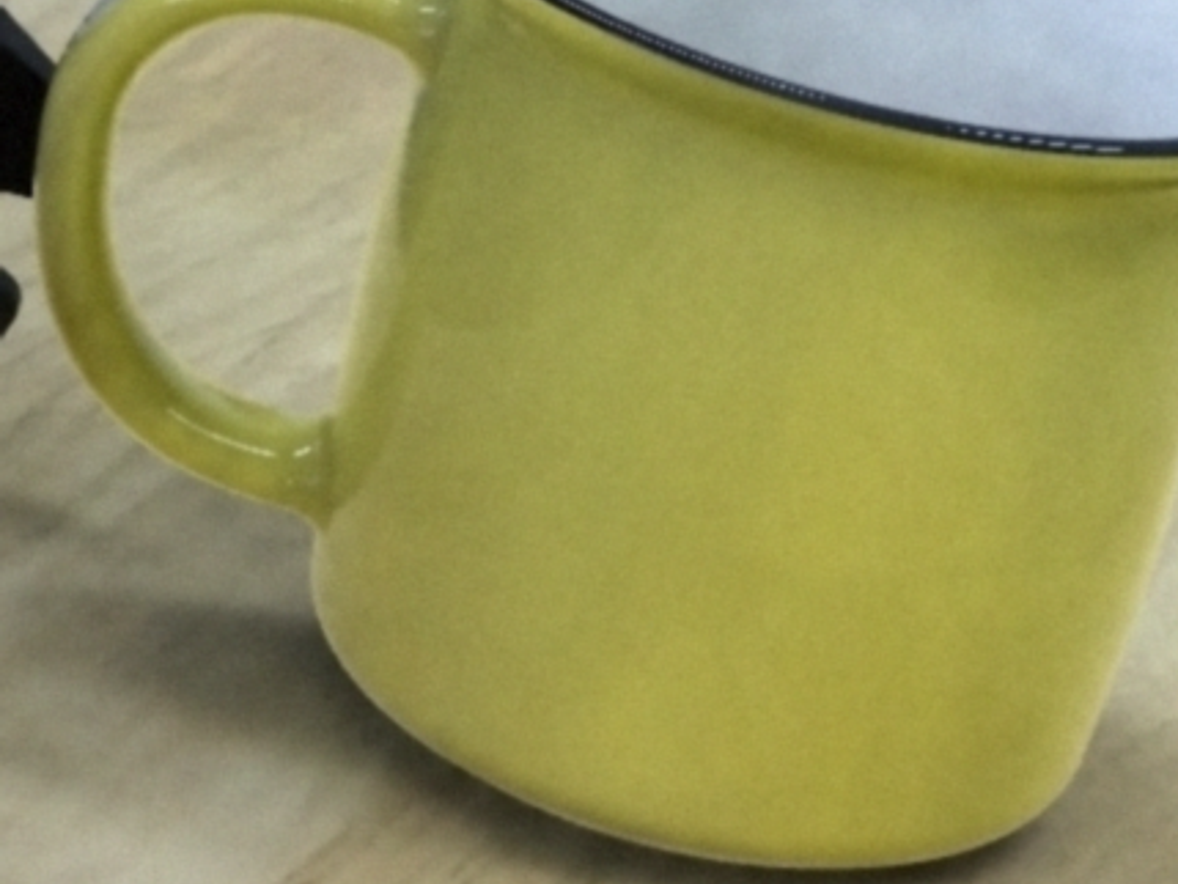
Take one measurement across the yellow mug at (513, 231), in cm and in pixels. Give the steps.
Physical span ≈ 12.0 cm
Edge pixels: (60, 59), (1177, 484)
Span in the image = √((1177 - 60)² + (484 - 59)²) = 1195 px
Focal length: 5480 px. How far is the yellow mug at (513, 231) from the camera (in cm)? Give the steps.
Distance = focal length × physical span / span in the image = 5480 × 12.0 / 1195 = 55.0 cm
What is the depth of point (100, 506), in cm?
59.5
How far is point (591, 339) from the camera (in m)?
0.53
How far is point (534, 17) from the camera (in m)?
0.52
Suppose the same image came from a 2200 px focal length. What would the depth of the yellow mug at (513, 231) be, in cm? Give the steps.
Distance = focal length × physical span / span in the image = 2200 × 12.0 / 1195 = 22.1 cm
